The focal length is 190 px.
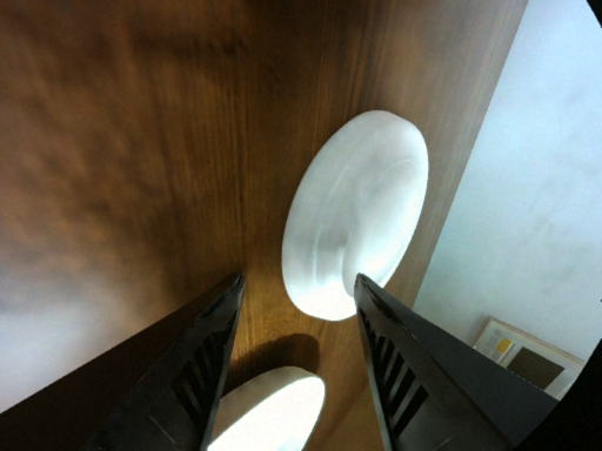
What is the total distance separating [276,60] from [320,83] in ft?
0.088

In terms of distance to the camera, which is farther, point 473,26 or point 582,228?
point 582,228

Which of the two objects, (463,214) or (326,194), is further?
(463,214)

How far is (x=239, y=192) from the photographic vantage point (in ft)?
0.282

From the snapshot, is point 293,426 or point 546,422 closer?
point 546,422

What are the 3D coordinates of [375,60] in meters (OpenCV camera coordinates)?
(0.046, -0.103, 0.115)

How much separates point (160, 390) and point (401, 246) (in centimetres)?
21.1

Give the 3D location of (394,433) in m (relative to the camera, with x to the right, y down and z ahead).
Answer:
(0.031, 0.070, 0.062)

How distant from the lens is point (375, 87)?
0.405 ft

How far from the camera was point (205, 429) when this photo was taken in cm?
6.4

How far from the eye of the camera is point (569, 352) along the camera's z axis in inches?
13.22

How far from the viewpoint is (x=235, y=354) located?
0.120 m

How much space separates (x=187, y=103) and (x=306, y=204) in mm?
65

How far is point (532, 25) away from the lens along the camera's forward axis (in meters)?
0.292

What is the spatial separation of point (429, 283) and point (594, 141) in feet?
1.194

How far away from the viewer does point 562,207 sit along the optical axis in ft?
1.008

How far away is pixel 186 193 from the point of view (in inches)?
2.84
